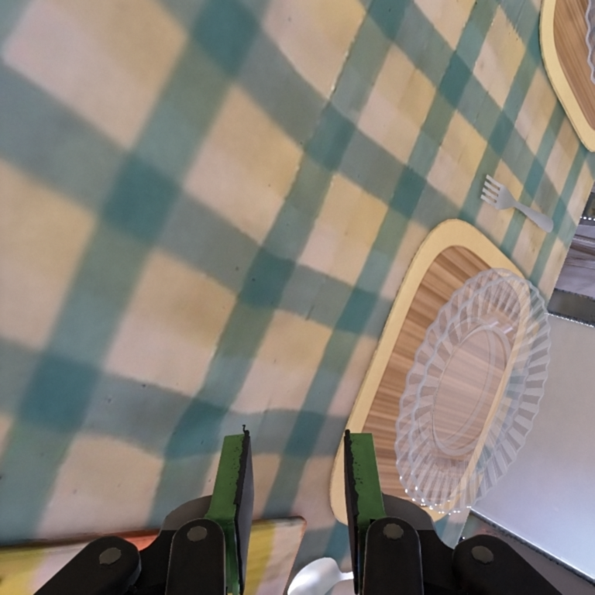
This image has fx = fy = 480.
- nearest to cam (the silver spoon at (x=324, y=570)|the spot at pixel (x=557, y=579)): silver spoon at (x=324, y=570)
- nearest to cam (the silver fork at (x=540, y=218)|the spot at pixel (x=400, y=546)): spot at pixel (x=400, y=546)
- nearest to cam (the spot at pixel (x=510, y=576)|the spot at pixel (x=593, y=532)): spot at pixel (x=510, y=576)
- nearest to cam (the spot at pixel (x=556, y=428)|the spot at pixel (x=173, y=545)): spot at pixel (x=173, y=545)
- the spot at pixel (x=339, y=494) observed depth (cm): 37.6
